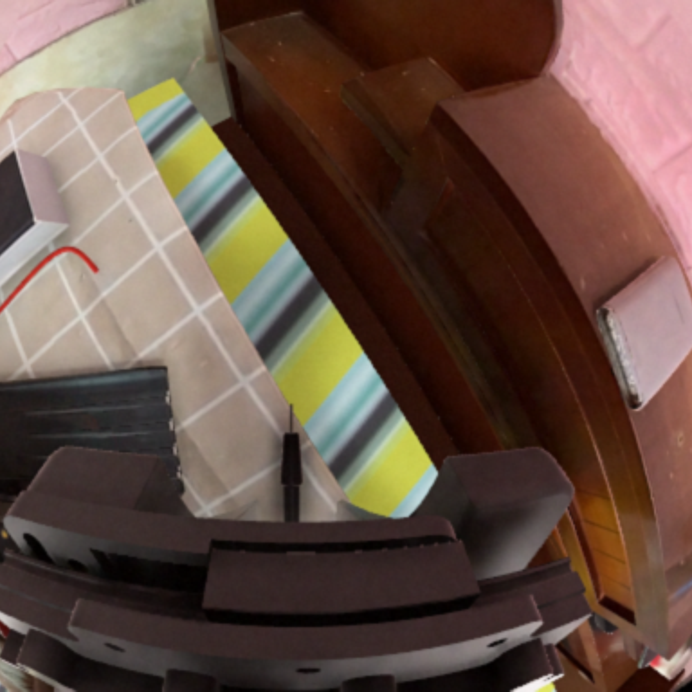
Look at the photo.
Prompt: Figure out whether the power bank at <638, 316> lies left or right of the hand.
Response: Right

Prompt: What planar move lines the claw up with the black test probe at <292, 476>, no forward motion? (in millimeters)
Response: Left by 2 millimetres, then up by 14 millimetres

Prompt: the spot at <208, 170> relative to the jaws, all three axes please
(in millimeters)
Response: Left by 107 millimetres, then up by 147 millimetres, then forward by 342 millimetres

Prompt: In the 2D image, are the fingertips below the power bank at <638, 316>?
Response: Yes

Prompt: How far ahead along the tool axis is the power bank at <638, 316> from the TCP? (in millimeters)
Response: 31 millimetres

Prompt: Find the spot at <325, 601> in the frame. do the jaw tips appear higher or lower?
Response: Higher

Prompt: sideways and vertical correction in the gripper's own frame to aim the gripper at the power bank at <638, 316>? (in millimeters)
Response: Right by 191 millimetres, then up by 81 millimetres

